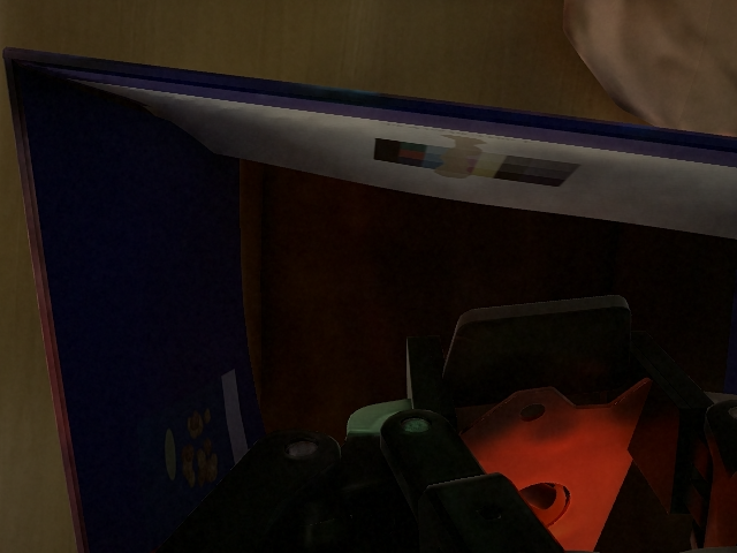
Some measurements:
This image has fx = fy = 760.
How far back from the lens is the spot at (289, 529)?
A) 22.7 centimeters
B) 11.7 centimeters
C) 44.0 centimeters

B

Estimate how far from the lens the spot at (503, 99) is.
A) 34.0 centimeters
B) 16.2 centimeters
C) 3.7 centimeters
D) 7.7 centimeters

A

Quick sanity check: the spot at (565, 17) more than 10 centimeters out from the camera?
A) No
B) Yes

B

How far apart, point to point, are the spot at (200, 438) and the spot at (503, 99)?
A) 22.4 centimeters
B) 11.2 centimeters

A

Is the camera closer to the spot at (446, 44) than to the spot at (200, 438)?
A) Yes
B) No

B

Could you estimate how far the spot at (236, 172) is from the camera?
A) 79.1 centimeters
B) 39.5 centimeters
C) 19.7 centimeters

C

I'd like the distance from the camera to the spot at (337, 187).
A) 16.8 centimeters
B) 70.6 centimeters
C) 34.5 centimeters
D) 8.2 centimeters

C

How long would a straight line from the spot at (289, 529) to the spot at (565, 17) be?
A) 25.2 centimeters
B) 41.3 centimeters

A

